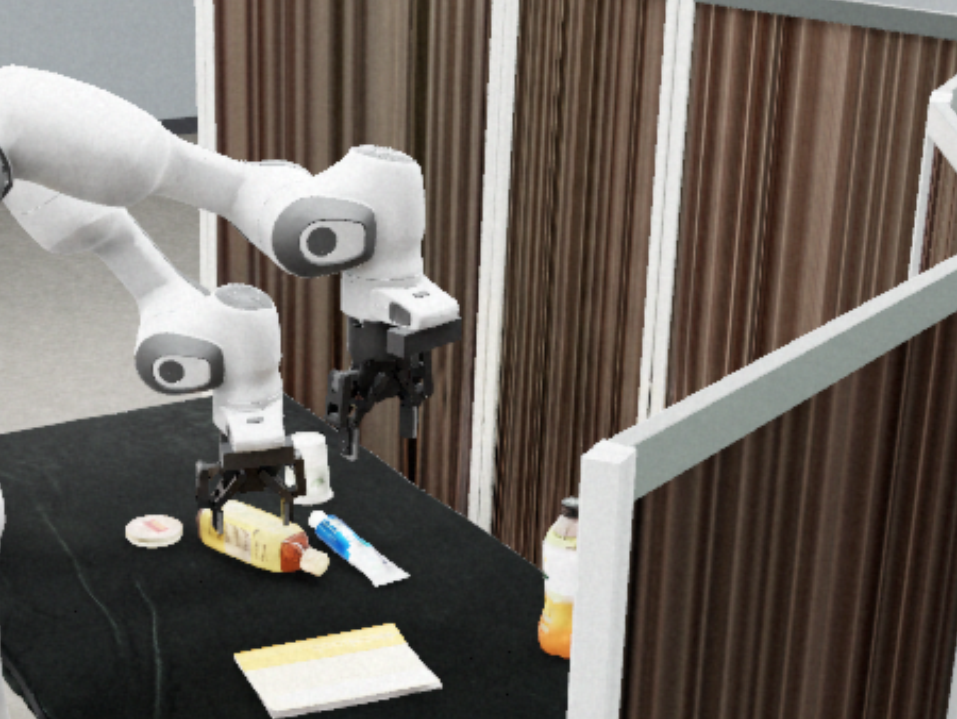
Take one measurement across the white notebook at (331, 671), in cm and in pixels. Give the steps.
Actual size ≈ 20.9 cm
Edges: (253, 687), (416, 655)
Size in the image = √((416 − 253)² + (687 − 655)²) = 166 px
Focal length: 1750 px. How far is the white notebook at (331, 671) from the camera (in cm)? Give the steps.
Depth = focal length × actual size / size in the image = 1750 × 20.9 / 166 = 220.3 cm
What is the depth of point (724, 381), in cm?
89.5
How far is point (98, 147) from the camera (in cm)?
168.6
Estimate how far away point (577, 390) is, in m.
2.854
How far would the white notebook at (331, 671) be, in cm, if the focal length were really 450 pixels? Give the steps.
Depth = focal length × actual size / size in the image = 450 × 20.9 / 166 = 56.7 cm
